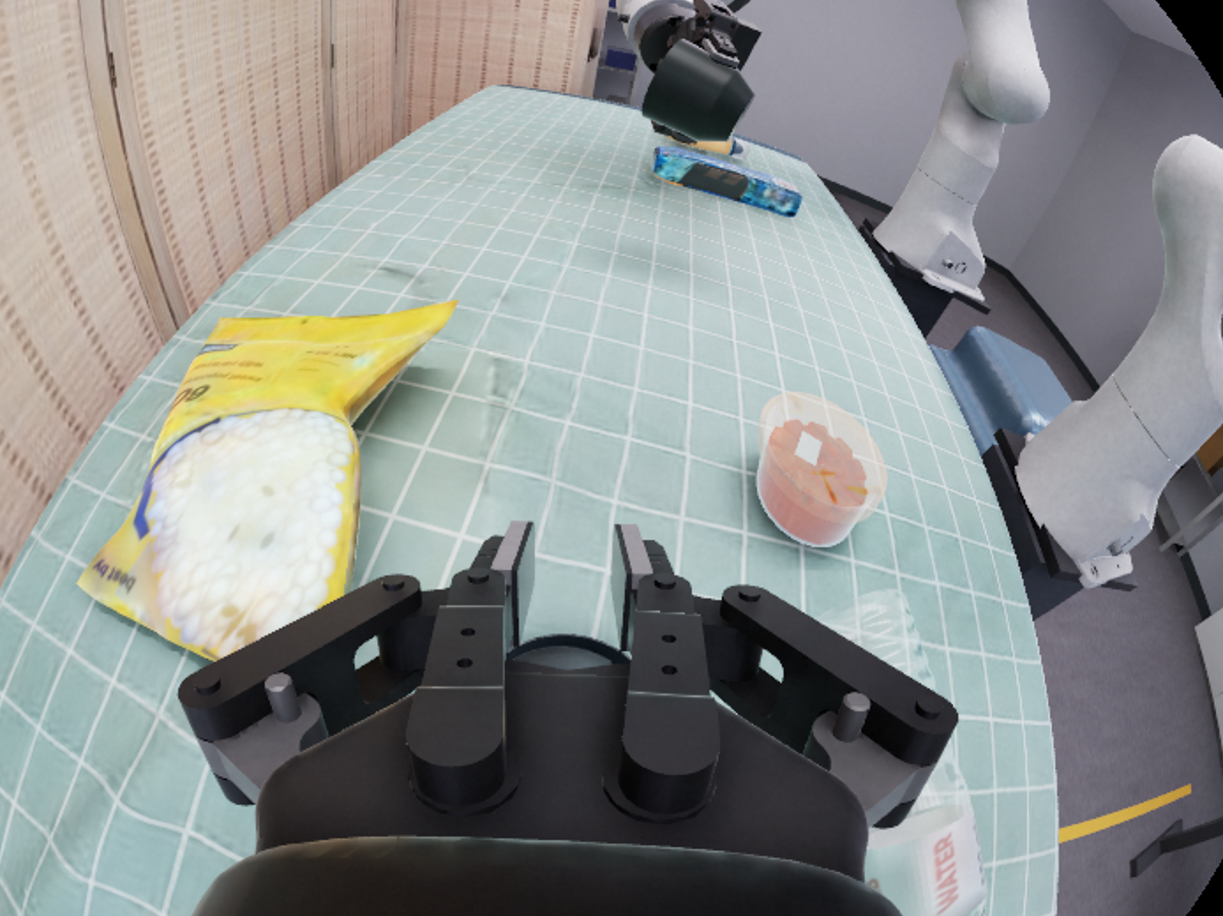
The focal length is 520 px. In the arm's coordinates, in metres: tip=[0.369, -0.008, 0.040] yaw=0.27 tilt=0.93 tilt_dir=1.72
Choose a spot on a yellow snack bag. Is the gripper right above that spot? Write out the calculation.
Yellow snack bag: pixel (228, 540)
Spot straight below the gripper: (539, 654)
Error right in the image ≈ -0.144 m
Error up in the image ≈ 0.017 m
Image right, in the arm's axes = (cos(yaw), sin(yaw)) = (cos(0.27), sin(0.27)) = (0.964, 0.267)
Image up, in the arm's axes = (-sin(yaw), cos(yaw)) = (-0.267, 0.964)
Move = error right · image right + error up · image up = -0.144 · (0.964, 0.267) + 0.017 · (-0.267, 0.964) = (-0.143, -0.022) m
Target = tip + move = (0.369, -0.008) + (-0.143, -0.022) = (0.226, -0.030) m
Length of the move = √((-0.143)² + (-0.022)²) = 0.145 m
Lined up (within 0.02 m)? 0.145 ≥ 0.02, so no
